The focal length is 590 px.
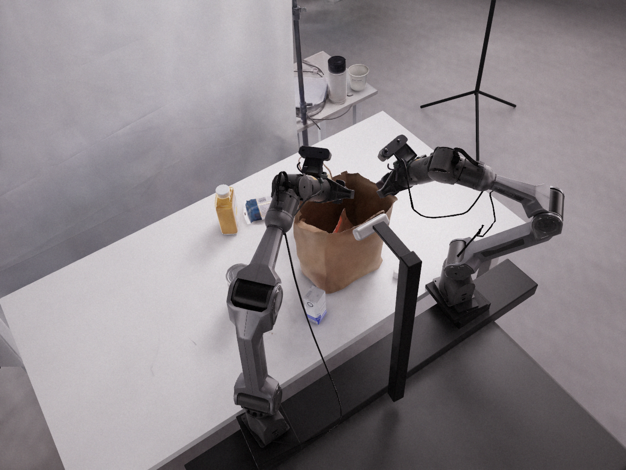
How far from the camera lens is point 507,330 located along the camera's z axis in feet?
7.863

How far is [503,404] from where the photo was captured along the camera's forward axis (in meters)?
1.476

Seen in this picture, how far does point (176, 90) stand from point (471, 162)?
44.84 inches

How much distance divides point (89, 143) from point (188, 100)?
1.185 feet

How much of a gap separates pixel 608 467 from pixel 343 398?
2.058 ft

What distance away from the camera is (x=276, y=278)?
1138mm

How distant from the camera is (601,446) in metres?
1.396

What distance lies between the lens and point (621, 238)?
2.671 meters

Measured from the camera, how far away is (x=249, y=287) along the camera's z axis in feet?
3.730

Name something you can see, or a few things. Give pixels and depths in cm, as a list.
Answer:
- yellow bottle (227, 213): 173.6 cm
- paper cup (359, 77): 242.3 cm
- white flask (336, 75): 234.4 cm
- small white box (316, 315): 155.2 cm

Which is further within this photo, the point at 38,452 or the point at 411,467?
the point at 38,452

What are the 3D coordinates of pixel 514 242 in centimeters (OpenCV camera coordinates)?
(47.1, 1.7, 138.2)

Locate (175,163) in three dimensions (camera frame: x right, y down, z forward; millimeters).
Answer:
(-507, -265, 2191)

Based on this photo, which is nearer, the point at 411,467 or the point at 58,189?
the point at 411,467

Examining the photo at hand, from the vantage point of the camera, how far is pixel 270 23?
199.6cm

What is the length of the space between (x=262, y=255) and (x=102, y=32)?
102.0 cm

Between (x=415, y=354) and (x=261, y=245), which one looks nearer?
(x=261, y=245)

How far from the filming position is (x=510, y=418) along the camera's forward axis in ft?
4.765
